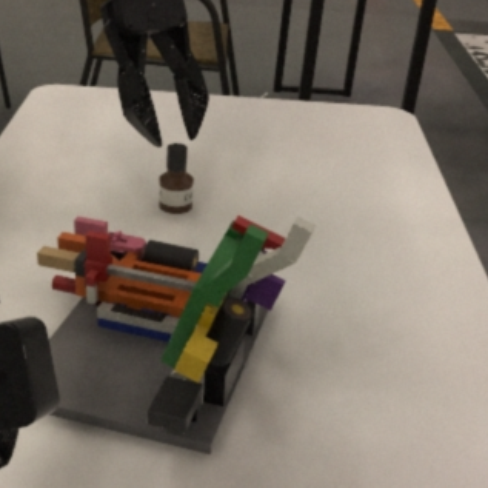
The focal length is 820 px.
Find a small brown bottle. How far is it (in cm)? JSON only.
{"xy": [174, 151], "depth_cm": 92.4}
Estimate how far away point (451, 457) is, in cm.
64.1
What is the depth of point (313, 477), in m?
0.614
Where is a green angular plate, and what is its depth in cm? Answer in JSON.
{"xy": [220, 276], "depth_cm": 55.4}
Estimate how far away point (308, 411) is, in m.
0.677
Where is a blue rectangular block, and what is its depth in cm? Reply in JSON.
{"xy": [105, 320], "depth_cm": 73.2}
